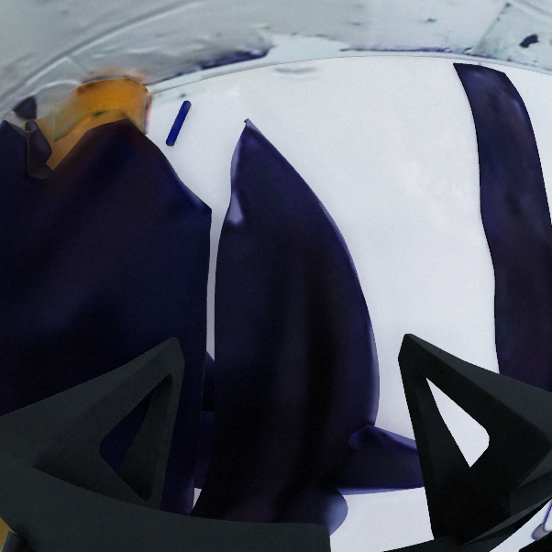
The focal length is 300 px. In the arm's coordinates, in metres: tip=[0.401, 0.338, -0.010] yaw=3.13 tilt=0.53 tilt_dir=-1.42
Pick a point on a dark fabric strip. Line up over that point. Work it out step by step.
Dark fabric strip: at (527, 248)
Spot straight below the gripper: (294, 344)
Gap right in the picture ≈ 0.142 m
Gap up in the picture ≈ 0.042 m
Picture right, in the arm's axes = (cos(yaw), sin(yaw)) = (cos(3.13), sin(3.13)) = (-1.000, 0.012)
Picture up, in the arm's axes = (-sin(yaw), cos(yaw)) = (-0.012, -1.000)
Move = gap right · picture right + gap up · picture up = 0.142 · (-1.000, 0.012) + 0.042 · (-0.012, -1.000) = (-0.143, -0.040) m
Target = tip + move = (0.401, 0.338) + (-0.143, -0.040) = (0.258, 0.298) m
Distance to move = √((-0.143)² + (-0.040)²) = 0.148 m
Lined up to begin with (within 0.02 m)? 0.148 ≥ 0.02, so no
